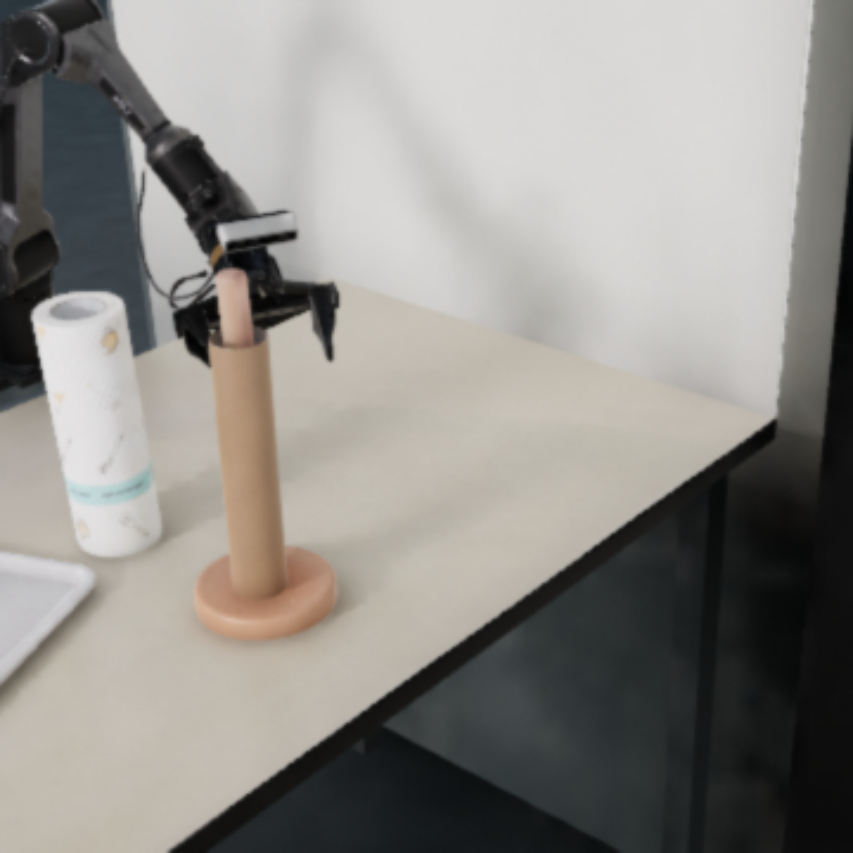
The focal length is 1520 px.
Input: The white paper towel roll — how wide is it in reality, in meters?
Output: 0.08
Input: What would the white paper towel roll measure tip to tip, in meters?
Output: 0.26
